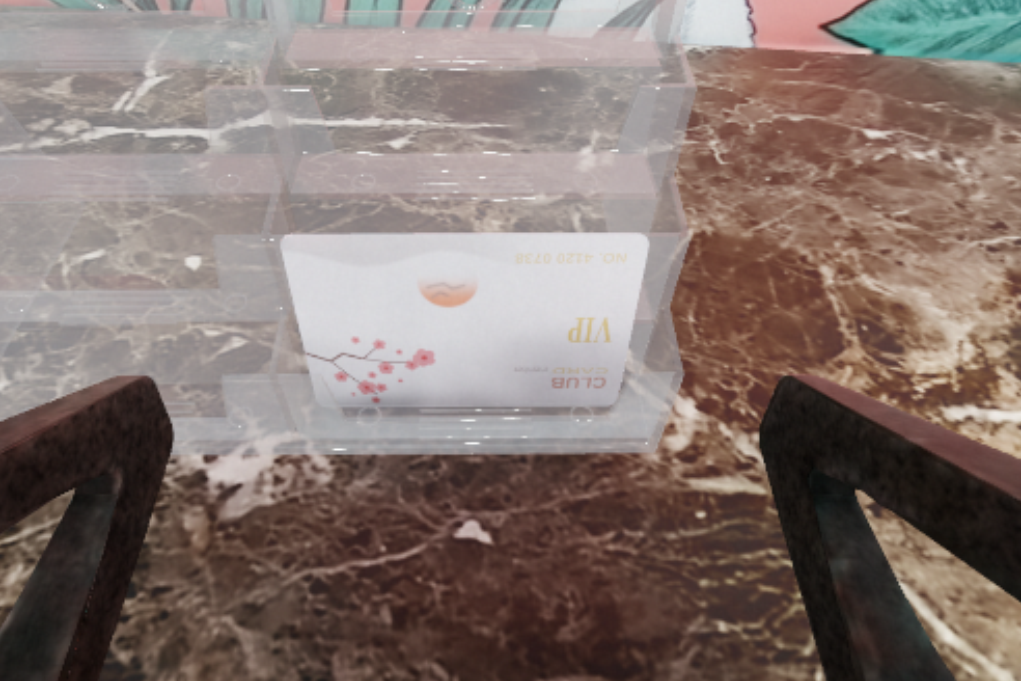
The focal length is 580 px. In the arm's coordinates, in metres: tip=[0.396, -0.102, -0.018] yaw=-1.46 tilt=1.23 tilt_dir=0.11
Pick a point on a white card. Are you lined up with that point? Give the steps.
White card: at (445, 306)
Where the gripper would land if lowered straight down: (469, 551)
Offset right in the image ≈ -0.007 m
Offset up in the image ≈ 0.050 m
Image right, in the arm's axes = (cos(yaw), sin(yaw)) = (cos(-1.46), sin(-1.46)) = (0.111, -0.994)
Image up, in the arm's axes = (-sin(yaw), cos(yaw)) = (0.994, 0.111)
Move = offset right × image right + offset up × image up = -0.007 × (0.111, -0.994) + 0.050 × (0.994, 0.111) = (0.049, 0.013) m
New position = tip + move = (0.396, -0.102) + (0.049, 0.013) = (0.445, -0.089) m
Distance to move = √(0.049² + 0.013²) = 0.051 m
Lined up (within 0.02 m)? 0.051 ≥ 0.02, so no
